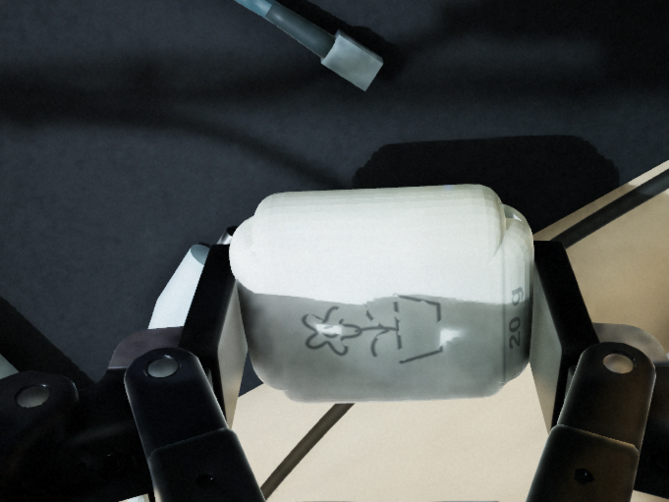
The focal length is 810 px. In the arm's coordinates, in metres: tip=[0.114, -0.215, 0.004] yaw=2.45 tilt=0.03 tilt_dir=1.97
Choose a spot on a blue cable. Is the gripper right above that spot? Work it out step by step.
Blue cable: at (316, 39)
Where the gripper would land: (382, 203)
Error right in the picture ≈ -0.014 m
Error up in the picture ≈ 0.045 m
Picture right, in the arm's axes = (cos(yaw), sin(yaw)) = (cos(2.45), sin(2.45)) = (-0.770, 0.638)
Picture up, in the arm's axes = (-sin(yaw), cos(yaw)) = (-0.638, -0.770)
Move = error right * picture right + error up * picture up = -0.014 * (-0.770, 0.638) + 0.045 * (-0.638, -0.770) = (-0.018, -0.044) m
Target = tip + move = (0.114, -0.215) + (-0.018, -0.044) = (0.096, -0.259) m
Length of the move = sqrt((-0.018)^2 + (-0.044)^2) = 0.048 m
Lined up (within 0.02 m)? 0.048 >= 0.02, so no
